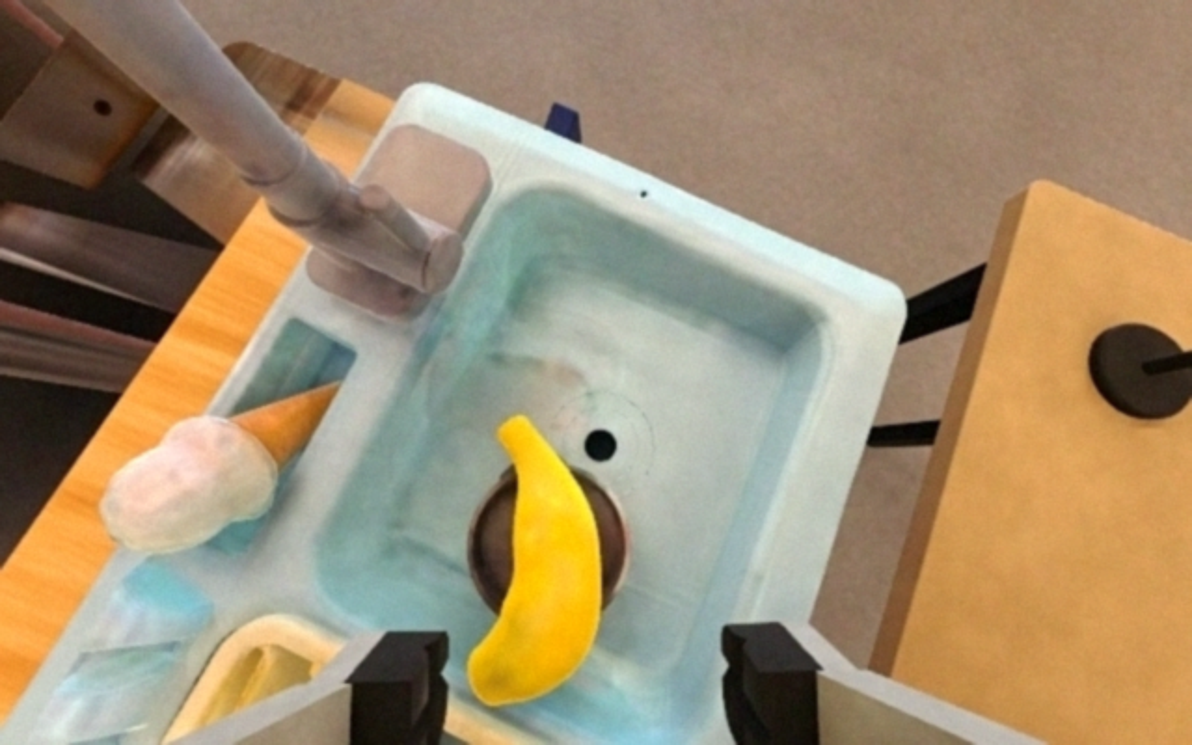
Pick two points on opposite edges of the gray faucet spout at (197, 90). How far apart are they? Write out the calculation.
Actual span: about 1.8 cm
Edge pixels: (175, 116), (227, 58)
Apparent span = sqrt((227 - 175)^2 + (116 - 58)^2) = 78 px
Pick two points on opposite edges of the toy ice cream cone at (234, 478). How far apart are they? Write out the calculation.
Actual span: about 4.2 cm
Edge pixels: (206, 417), (253, 519)
Apparent span = sqrt((253 - 206)^2 + (519 - 417)^2) = 112 px
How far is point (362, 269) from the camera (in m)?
0.18
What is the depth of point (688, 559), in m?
0.23
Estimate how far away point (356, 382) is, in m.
0.19
